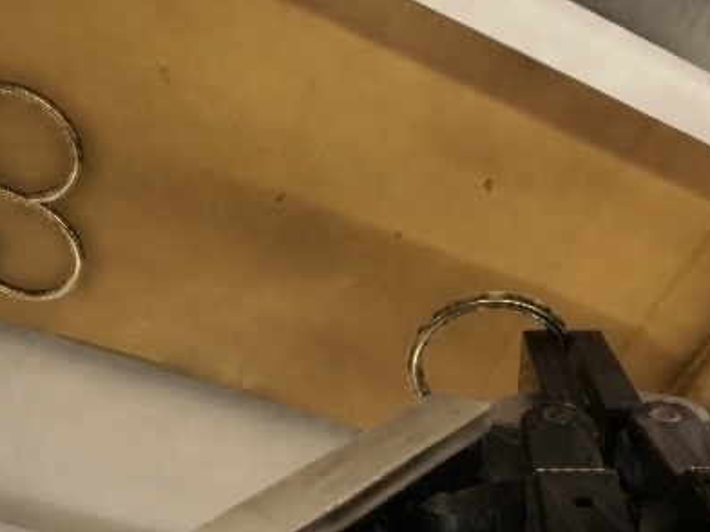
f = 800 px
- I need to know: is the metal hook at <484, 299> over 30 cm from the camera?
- no
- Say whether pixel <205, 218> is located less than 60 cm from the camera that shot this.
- yes
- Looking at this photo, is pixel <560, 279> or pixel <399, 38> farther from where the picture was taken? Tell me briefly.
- Probably pixel <560, 279>.
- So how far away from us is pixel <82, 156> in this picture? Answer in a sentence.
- That's 24.5 cm.
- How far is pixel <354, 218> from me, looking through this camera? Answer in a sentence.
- It's 25.3 cm away.
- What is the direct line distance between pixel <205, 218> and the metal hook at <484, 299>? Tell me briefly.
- Roughly 12.2 cm.
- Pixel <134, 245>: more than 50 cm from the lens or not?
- no
